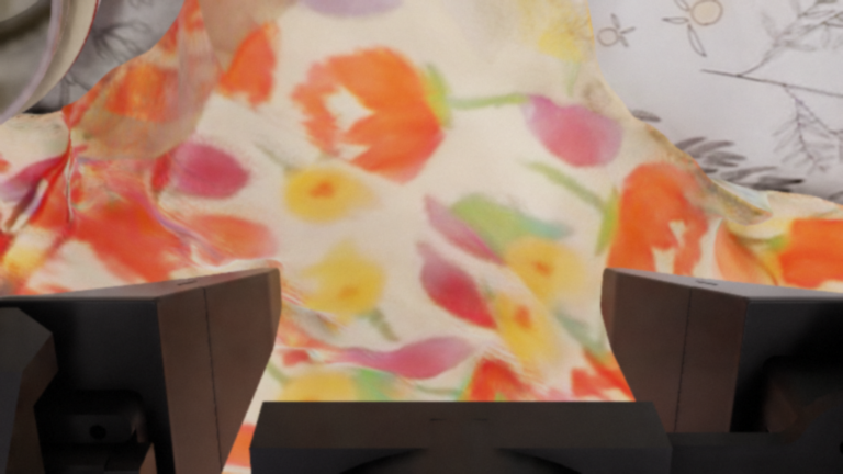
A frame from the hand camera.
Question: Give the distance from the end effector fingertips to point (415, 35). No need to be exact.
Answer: approx. 6 centimeters

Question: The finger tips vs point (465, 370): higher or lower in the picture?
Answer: higher

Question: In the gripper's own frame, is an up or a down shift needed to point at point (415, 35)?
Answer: up

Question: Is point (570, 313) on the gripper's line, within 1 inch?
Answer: no

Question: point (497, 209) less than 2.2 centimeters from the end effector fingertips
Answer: no

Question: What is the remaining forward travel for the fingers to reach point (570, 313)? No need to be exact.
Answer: approx. 5 centimeters

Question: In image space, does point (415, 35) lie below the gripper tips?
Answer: no

